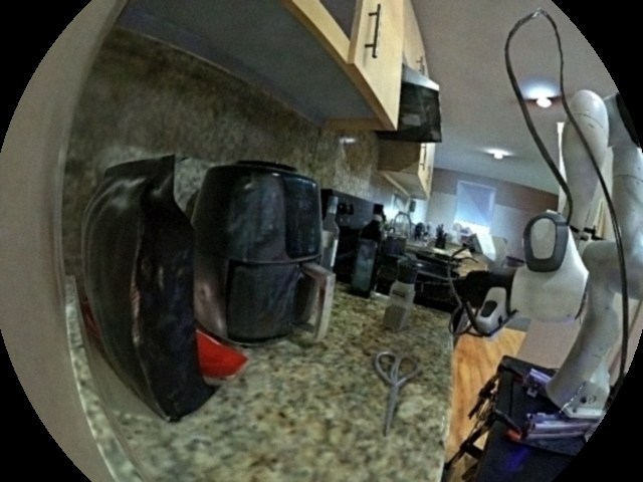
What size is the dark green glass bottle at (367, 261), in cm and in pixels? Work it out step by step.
True size ≈ 28.0 cm
Edge pixels: (360, 298), (377, 213)
Size in the image = √((377 − 360)² + (298 − 213)²) = 87 px
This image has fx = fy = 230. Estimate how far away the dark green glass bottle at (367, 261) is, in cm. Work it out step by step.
Depth = focal length × true size / size in the image = 230 × 28.0 / 87 = 74.0 cm
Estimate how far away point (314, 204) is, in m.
0.43
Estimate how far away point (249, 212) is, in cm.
34.5
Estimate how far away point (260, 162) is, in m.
0.39
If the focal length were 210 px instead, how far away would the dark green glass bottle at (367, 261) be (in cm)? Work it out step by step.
Depth = focal length × true size / size in the image = 210 × 28.0 / 87 = 67.6 cm
